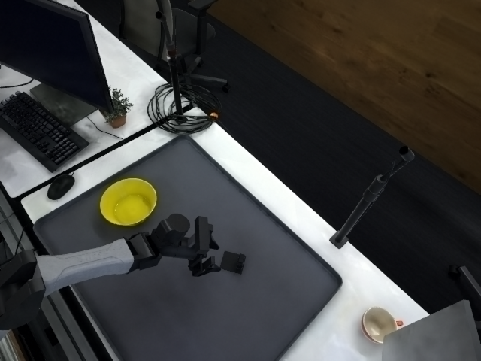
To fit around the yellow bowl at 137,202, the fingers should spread 17.5 cm.
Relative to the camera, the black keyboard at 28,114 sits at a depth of 126.1 cm.
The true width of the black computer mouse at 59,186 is 6.0 cm.
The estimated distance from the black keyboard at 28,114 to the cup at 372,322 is 143.7 cm.
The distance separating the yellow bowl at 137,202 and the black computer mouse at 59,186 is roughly 26.9 cm.
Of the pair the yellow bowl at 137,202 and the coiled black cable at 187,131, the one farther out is the coiled black cable.
